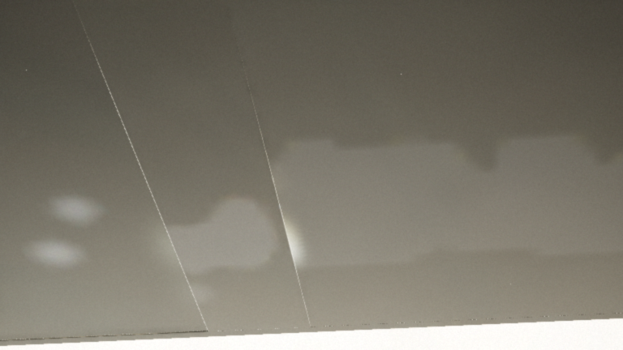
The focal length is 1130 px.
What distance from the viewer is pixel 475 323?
4721mm

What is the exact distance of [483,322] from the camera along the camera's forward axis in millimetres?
4708

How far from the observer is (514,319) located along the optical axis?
184.54 inches

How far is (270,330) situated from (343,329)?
1.023ft

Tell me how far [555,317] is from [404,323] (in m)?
0.625

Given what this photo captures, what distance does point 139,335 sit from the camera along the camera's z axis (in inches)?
191.20

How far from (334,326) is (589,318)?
41.75 inches

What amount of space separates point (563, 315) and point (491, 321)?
29.6 cm

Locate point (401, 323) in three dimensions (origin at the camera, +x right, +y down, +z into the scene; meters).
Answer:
(0.377, 0.626, 4.731)

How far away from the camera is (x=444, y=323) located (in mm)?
4725

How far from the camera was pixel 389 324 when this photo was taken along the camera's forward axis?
473.8cm

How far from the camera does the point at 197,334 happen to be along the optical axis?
4.836 m

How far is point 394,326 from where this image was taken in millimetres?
4749

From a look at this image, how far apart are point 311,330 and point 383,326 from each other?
308 millimetres

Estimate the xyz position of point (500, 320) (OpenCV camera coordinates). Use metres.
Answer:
(0.790, 0.608, 4.695)

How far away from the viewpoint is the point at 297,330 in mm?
4798

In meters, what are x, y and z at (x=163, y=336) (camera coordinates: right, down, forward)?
(-0.639, 0.699, 4.859)

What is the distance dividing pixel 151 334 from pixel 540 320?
5.425 ft
